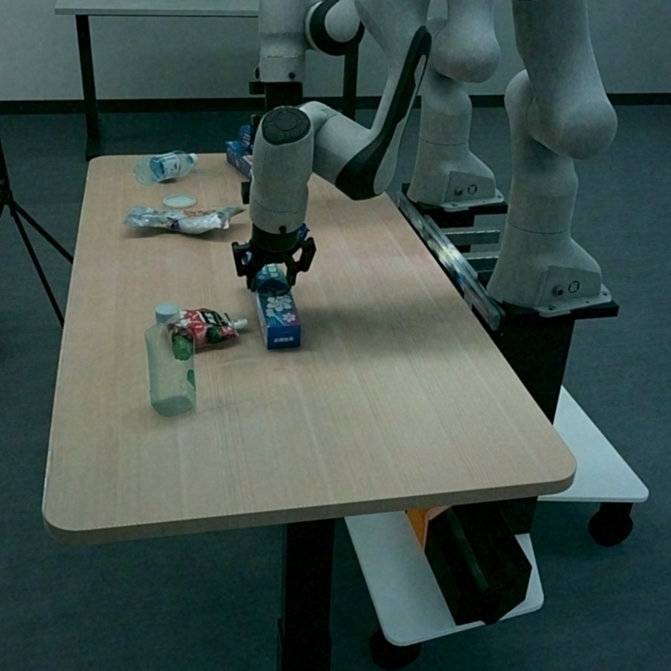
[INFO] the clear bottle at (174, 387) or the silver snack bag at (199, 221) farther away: the silver snack bag
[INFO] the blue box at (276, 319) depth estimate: 1.34 m
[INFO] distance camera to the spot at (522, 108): 1.38 m
